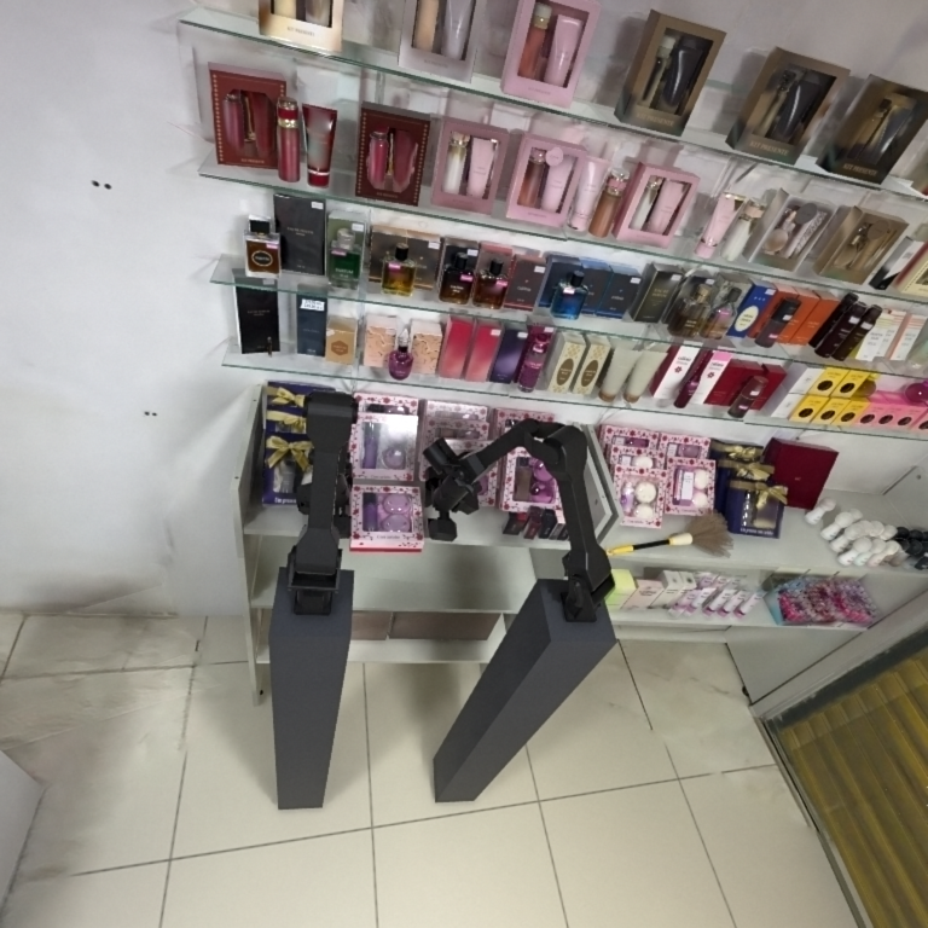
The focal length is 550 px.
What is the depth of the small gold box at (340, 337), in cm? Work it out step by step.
Actual size ≈ 10.0 cm
Opposite edges: (339, 362), (342, 319)
Apparent size = sqrt((342 - 339)^2 + (362 - 319)^2) = 43 px
Distance = focal length * actual size / apparent size = 550 * 10.0 / 43 = 127.9 cm
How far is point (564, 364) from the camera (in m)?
1.36
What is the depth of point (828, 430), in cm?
157.0
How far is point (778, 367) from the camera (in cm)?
149.1
